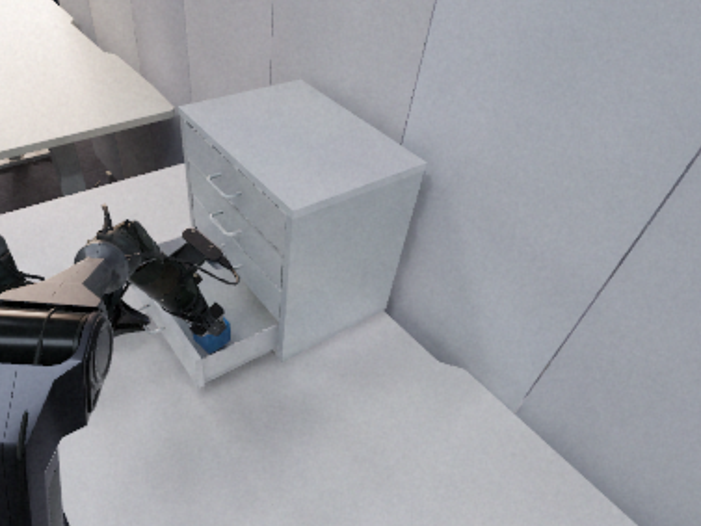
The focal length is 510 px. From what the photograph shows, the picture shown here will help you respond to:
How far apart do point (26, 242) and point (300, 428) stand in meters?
0.746

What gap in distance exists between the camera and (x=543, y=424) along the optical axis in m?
0.899

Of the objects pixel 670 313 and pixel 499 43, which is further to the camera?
pixel 499 43

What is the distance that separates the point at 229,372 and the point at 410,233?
427mm

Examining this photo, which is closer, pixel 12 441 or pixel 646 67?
pixel 12 441

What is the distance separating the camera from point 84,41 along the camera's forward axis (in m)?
1.911

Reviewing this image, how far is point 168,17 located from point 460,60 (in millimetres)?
1005

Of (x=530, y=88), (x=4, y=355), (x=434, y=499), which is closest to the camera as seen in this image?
(x=4, y=355)

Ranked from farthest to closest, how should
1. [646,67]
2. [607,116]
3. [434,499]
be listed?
[434,499], [607,116], [646,67]

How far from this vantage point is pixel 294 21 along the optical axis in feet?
3.384

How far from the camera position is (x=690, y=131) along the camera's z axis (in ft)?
1.973

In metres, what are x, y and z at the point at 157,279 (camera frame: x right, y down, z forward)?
(-0.256, 0.024, 0.645)

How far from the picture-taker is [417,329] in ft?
3.524

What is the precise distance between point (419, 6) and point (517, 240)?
1.251 feet

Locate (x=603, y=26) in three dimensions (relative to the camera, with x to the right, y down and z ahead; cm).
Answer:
(28.1, -26.3, 63.3)

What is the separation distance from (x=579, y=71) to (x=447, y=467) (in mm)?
595

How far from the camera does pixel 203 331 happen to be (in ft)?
2.373

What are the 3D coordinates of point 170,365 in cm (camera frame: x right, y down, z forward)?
(-33.1, 18.8, 88.5)

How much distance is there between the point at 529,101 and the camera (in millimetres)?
729

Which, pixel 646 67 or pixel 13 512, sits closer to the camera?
pixel 13 512

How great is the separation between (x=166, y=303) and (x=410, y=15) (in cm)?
57.1

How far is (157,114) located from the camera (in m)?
1.569

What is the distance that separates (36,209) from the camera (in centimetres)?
115.5
